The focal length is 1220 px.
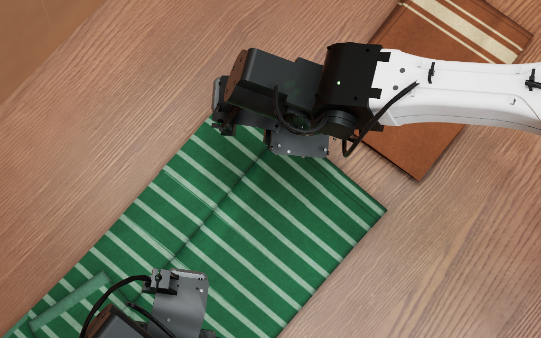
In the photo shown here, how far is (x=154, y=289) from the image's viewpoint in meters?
1.195

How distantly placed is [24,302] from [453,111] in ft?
1.933

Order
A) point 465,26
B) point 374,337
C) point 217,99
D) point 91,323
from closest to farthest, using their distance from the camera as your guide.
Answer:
point 91,323, point 217,99, point 374,337, point 465,26

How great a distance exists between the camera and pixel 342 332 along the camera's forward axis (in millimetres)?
1427

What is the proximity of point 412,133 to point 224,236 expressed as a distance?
263 mm

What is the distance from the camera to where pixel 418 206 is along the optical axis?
1.480 metres

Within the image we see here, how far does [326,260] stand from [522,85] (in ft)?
1.422

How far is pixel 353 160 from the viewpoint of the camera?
58.97 inches

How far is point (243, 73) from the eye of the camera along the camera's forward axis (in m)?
1.195

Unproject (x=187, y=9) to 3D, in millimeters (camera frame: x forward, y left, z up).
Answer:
(1561, 107, 204)

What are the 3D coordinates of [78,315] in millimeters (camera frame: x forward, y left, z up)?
(1413, 223, -170)

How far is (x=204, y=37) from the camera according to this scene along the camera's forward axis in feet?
5.080

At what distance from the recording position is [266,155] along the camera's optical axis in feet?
4.897

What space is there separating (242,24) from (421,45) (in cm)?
22.9

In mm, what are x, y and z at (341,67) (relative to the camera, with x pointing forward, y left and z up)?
(1166, -68, 97)

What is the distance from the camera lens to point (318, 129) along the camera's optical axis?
3.799 feet

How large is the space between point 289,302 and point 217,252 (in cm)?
10.5

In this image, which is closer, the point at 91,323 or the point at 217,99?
the point at 91,323

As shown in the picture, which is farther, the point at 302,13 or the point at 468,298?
the point at 302,13

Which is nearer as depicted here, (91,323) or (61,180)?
(91,323)

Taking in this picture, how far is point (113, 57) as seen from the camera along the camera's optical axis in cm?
153.6

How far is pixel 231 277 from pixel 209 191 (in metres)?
0.109

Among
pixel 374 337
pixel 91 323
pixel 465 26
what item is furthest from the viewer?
pixel 465 26
